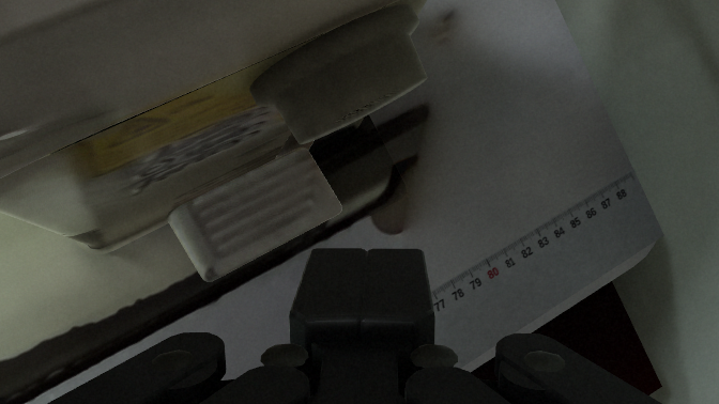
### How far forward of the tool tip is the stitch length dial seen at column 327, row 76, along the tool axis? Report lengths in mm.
74 millimetres.

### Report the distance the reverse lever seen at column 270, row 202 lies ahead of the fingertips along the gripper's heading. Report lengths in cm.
12.3 centimetres.

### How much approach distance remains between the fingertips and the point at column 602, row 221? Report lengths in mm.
230 millimetres.

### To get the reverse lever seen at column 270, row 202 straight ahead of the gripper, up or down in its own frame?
Down.

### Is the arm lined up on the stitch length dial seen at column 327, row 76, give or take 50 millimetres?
Yep.

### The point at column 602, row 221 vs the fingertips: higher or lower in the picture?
Higher.

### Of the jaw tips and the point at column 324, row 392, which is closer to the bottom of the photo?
The point at column 324, row 392.

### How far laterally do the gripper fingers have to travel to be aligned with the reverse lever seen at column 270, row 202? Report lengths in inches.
1.4 inches to the left.

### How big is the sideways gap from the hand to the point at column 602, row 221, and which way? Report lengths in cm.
10.8 centimetres to the right.

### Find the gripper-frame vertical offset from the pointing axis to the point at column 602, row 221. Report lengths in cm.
7.1 centimetres down.

